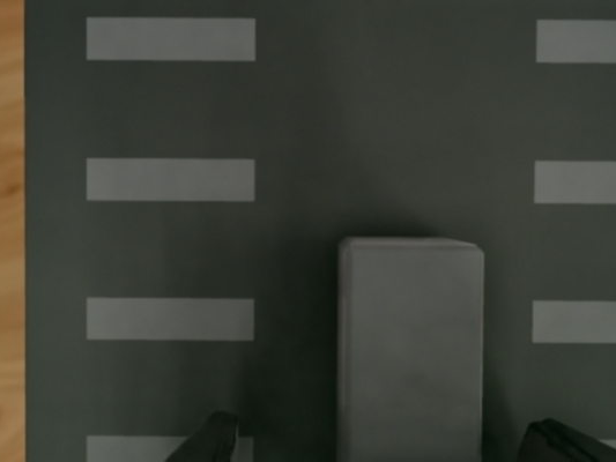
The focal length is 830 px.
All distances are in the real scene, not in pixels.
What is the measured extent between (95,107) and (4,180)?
178mm

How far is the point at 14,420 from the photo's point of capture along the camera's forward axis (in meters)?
0.283

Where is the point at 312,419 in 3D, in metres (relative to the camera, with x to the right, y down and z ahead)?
(0.001, 0.027, 0.120)

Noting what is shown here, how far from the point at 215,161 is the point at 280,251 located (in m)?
0.016

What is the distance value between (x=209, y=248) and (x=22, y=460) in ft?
0.654

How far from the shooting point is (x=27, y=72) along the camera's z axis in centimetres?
11.9

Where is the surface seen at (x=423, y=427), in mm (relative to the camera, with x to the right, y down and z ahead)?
(13, 23, 96)

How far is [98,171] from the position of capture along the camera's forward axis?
4.69 inches

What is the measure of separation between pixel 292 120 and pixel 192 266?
0.083 ft

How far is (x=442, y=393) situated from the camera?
0.096 meters

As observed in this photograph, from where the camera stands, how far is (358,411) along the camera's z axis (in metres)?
0.096

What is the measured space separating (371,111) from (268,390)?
43 millimetres

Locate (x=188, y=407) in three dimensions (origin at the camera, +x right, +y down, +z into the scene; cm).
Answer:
(-1.7, 2.5, 12.0)

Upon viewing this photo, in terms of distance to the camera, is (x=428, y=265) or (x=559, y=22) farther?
(x=559, y=22)

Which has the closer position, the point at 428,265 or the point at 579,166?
the point at 428,265

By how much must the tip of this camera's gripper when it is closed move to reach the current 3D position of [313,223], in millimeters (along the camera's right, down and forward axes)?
(-9, -25, 14)

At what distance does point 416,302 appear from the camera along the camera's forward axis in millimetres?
96

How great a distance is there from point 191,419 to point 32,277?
0.031 meters

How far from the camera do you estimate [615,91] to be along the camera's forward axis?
11.9 cm

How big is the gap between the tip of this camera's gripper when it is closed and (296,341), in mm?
20

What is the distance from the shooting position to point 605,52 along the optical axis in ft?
0.389

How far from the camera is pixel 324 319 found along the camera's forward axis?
12.0 cm

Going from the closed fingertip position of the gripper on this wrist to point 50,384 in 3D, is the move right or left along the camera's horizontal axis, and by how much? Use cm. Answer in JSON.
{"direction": "left", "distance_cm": 4.7}

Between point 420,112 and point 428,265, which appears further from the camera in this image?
point 420,112
